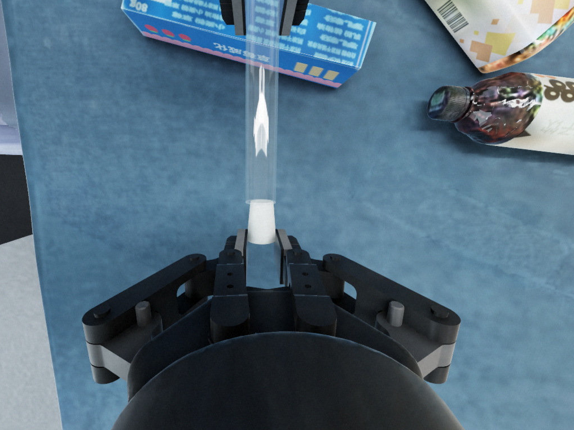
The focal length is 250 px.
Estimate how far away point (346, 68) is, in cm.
22.2
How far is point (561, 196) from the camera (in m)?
0.290
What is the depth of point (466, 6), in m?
0.226
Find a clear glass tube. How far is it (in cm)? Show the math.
Location: (262, 94)
Opposite edges: (246, 69), (278, 69)
Span in the image = 278 - 246 = 32 px
Real span ≈ 1.9 cm
Depth = focal length * real span / span in the image = 250 * 1.9 / 32 = 14.8 cm
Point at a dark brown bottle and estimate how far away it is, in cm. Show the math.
Location: (505, 106)
Opposite edges: (529, 149), (538, 74)
Span in the image = sqrt((538 - 529)^2 + (149 - 74)^2) = 76 px
Real span ≈ 6.8 cm
Depth = focal length * real span / span in the image = 250 * 6.8 / 76 = 22.4 cm
